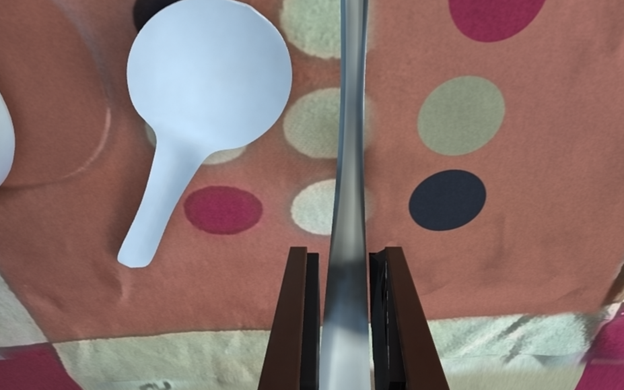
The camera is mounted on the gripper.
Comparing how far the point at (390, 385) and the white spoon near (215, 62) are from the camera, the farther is the white spoon near (215, 62).
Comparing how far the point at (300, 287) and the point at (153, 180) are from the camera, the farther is the point at (153, 180).
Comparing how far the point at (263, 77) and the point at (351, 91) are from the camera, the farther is the point at (263, 77).
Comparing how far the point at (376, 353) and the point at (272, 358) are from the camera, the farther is the point at (376, 353).
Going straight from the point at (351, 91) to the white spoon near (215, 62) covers 9.0 cm.
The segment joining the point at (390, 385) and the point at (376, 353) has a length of 2.3 cm.
